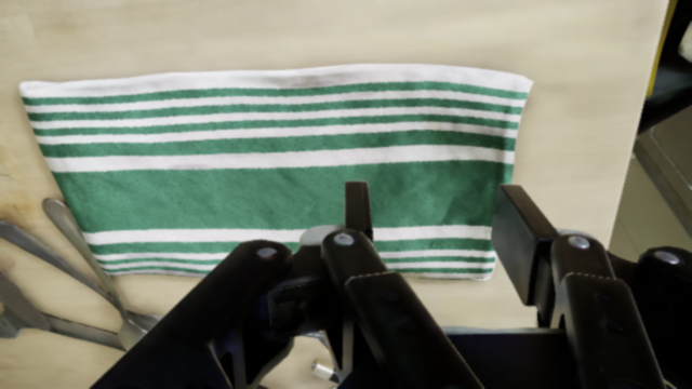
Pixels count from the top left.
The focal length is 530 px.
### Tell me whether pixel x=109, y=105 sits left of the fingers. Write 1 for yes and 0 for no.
1

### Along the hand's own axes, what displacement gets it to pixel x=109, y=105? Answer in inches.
Shift 7.0 inches left, 0.5 inches down and 7.1 inches forward.

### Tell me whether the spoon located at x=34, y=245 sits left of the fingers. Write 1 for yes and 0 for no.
1

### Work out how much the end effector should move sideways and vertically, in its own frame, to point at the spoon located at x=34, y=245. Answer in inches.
Move 10.8 inches left and 5.4 inches down.

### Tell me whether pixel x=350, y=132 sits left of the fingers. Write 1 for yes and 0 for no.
1

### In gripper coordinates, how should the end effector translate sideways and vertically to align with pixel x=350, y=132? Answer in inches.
The sideways and vertical offset from the gripper's axis to pixel x=350, y=132 is 0.9 inches left and 1.1 inches down.

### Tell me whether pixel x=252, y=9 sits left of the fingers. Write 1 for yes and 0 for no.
1

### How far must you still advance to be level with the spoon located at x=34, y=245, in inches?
About 8.6 inches, forward only.

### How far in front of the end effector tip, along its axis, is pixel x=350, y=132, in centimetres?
17.1 centimetres forward.

